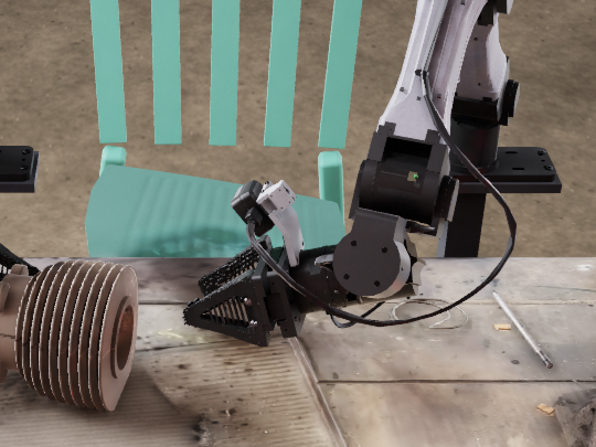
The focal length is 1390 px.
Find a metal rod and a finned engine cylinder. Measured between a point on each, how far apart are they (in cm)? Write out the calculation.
Metal rod: at (521, 328), depth: about 139.0 cm
Finned engine cylinder: at (55, 328), depth: about 120.5 cm
Offset in the image plane: about 44.1 cm
Depth offset = 139.0 - 120.5 = 18.5 cm
Distance = sqrt(offset in the image plane^2 + depth offset^2) = sqrt(44.1^2 + 18.5^2) = 47.8 cm
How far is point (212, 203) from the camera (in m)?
1.949
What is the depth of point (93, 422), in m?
1.256
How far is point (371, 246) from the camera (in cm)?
114.2
